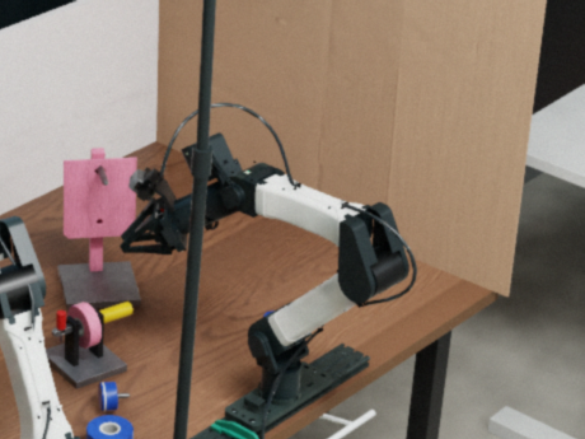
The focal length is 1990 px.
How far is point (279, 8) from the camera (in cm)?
363.8
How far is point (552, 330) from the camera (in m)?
4.832
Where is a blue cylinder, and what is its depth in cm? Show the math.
Position in the image: (106, 393)
Opposite edges: (98, 397), (129, 394)
Span in the image = √((129 - 98)² + (397 - 394)²) = 31 px
Physical span ≈ 5.2 cm
Depth = focal length · physical span / span in the image = 1990 · 5.2 / 31 = 333.8 cm
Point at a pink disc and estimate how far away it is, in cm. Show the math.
Position in the image: (92, 332)
Opposite edges: (78, 304), (94, 344)
Span in the image = √((94 - 78)² + (344 - 304)²) = 43 px
Physical span ≈ 7.0 cm
Depth = focal length · physical span / span in the image = 1990 · 7.0 / 43 = 324.0 cm
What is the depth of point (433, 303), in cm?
351.2
